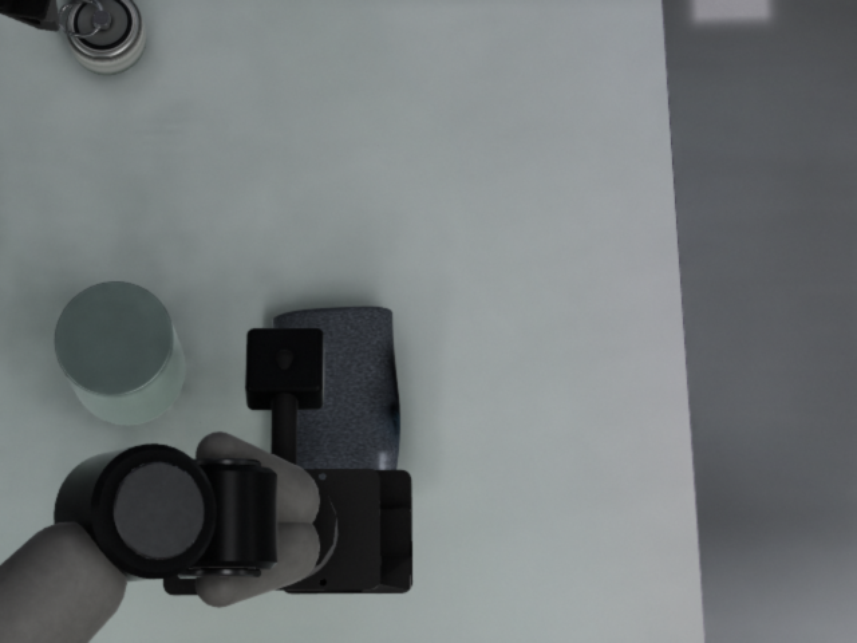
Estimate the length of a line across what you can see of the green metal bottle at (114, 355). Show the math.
Actual size ≈ 7.0 cm
Endpoints: (68, 379), (174, 326)
Apparent size = √((174 − 68)² + (379 − 326)²) = 119 px
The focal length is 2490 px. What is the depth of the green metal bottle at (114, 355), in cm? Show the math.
Depth = focal length × actual size ÷ apparent size = 2490 × 7.0 ÷ 119 = 146.5 cm
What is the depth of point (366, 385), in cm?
157.5
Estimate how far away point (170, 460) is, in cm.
118.0
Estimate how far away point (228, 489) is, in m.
1.220
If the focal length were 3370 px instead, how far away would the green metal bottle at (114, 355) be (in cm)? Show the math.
Depth = focal length × actual size ÷ apparent size = 3370 × 7.0 ÷ 119 = 198.2 cm
